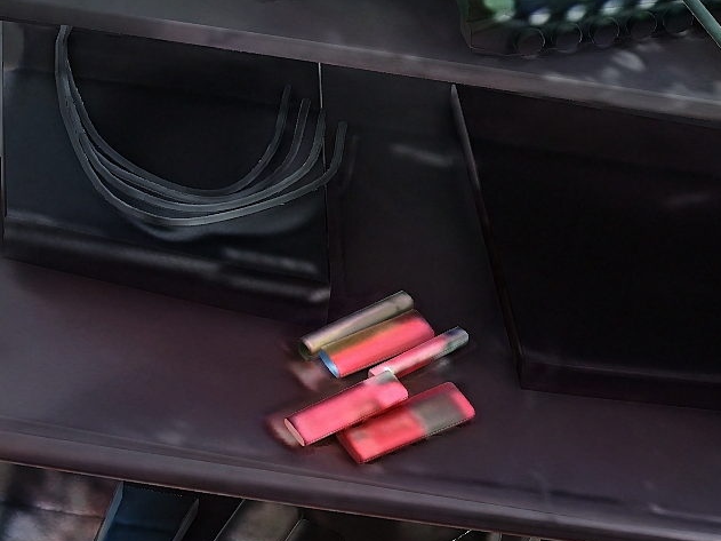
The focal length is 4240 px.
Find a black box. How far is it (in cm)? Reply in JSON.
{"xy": [648, 251], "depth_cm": 273.8}
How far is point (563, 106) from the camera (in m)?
2.83
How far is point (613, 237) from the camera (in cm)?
274.2
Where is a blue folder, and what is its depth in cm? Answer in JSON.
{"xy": [163, 519], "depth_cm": 285.8}
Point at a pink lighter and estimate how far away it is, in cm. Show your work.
Position in the image: (314, 424)
Endpoints: (292, 433), (401, 382)
Apparent size = sqrt((401 - 292)**2 + (433 - 382)**2) = 120 px
Physical size ~ 7.8 cm
Depth = focal length * physical size / apparent size = 4240 * 7.8 / 120 = 275.6 cm
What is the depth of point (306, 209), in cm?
269.5
